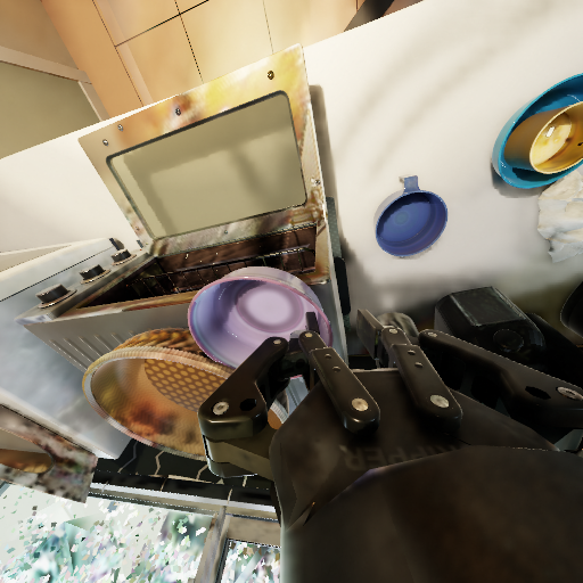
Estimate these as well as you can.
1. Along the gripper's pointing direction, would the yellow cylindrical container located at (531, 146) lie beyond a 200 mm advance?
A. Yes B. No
B. No
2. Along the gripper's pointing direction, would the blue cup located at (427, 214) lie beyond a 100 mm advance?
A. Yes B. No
A. Yes
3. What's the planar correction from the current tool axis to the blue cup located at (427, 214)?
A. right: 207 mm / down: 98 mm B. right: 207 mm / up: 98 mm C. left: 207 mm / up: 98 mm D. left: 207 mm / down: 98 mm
B. right: 207 mm / up: 98 mm
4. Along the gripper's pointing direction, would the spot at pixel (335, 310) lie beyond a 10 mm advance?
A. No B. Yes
B. Yes
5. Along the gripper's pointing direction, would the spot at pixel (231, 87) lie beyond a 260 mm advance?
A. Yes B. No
B. No
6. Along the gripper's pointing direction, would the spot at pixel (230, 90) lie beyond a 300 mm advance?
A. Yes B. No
B. No
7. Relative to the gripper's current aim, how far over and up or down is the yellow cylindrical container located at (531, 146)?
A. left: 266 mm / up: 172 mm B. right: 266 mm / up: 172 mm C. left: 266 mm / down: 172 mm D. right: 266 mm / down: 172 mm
B. right: 266 mm / up: 172 mm
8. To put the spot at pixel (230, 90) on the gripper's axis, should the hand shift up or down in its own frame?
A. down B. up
B. up
